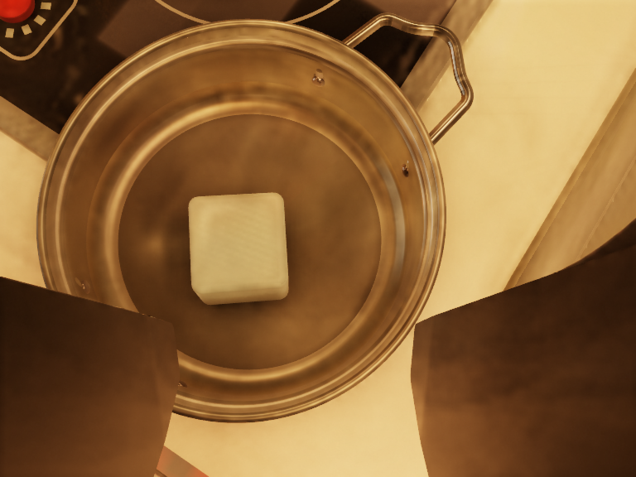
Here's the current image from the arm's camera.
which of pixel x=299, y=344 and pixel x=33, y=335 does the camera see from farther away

pixel x=299, y=344

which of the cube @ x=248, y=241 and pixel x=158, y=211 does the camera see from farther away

pixel x=158, y=211

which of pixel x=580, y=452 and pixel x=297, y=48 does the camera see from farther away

pixel x=297, y=48

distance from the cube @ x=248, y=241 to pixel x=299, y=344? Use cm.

3.7

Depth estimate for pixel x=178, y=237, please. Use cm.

20.2

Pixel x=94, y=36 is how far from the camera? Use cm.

21.7

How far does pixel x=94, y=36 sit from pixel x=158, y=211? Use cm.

6.0

